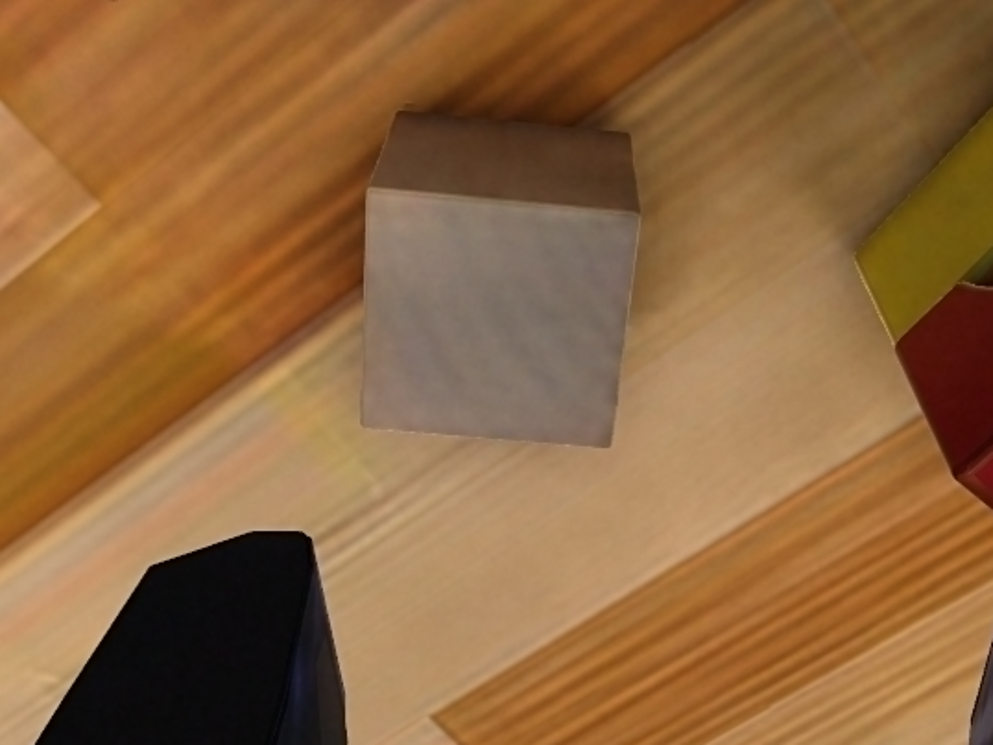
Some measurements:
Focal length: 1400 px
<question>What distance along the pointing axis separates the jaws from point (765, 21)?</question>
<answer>8.8 centimeters</answer>
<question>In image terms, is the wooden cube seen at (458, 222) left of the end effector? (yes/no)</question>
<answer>yes</answer>
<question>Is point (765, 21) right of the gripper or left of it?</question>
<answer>right</answer>
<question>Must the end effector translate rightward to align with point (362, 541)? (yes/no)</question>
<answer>no</answer>
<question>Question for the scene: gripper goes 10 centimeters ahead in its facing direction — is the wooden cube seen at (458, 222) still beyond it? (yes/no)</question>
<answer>no</answer>
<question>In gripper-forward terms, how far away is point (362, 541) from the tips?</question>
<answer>7.2 centimeters</answer>
